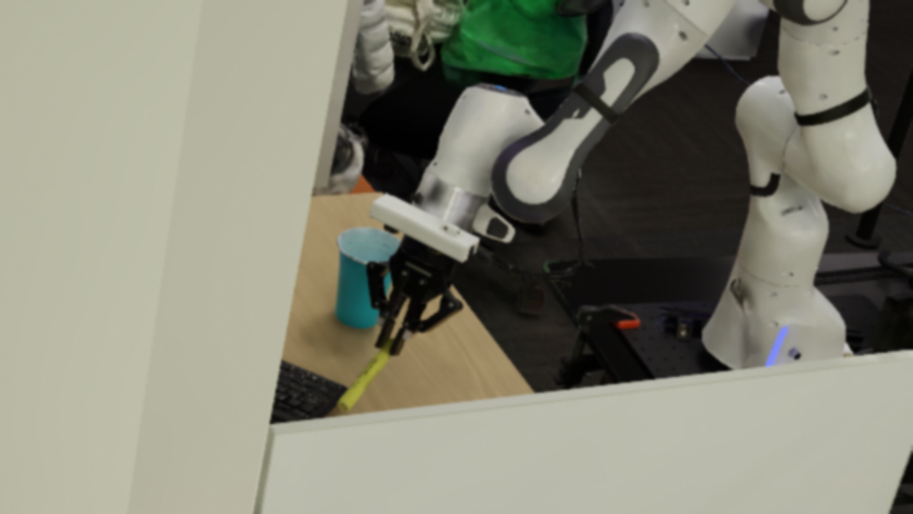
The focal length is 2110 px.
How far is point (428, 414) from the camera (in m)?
1.838
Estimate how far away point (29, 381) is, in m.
1.444
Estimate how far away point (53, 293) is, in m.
1.412
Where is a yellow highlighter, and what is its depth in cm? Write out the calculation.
Position in the image: (353, 390)
Edges: (341, 409), (385, 354)
Size in pixels = √((385 − 341)² + (409 − 354)²) = 70 px
True size ≈ 9.2 cm
Depth = focal length × true size ÷ size in pixels = 2110 × 9.2 ÷ 70 = 277.3 cm
